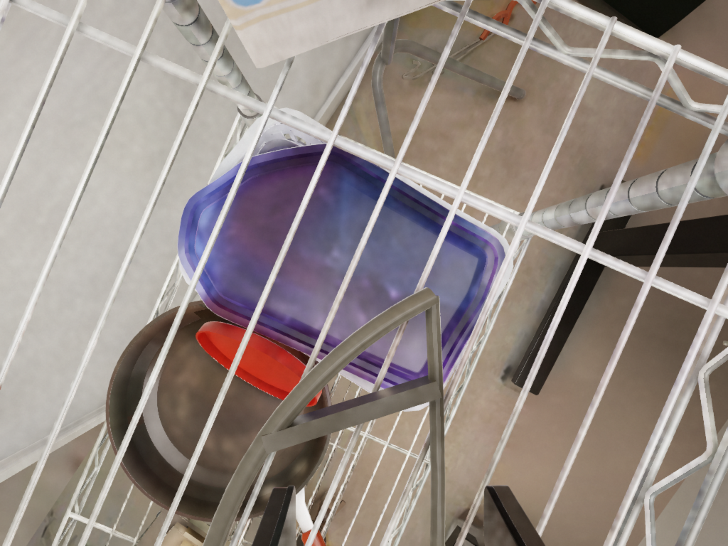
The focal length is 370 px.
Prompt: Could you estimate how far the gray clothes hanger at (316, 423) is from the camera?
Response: approx. 14.3 cm

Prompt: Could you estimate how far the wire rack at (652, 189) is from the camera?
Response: approx. 24.2 cm

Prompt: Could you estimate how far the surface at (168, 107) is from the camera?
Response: approx. 52.7 cm

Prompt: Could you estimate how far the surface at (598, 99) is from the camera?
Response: approx. 113.1 cm

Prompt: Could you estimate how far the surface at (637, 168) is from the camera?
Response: approx. 113.5 cm

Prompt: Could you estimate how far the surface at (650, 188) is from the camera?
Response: approx. 24.3 cm

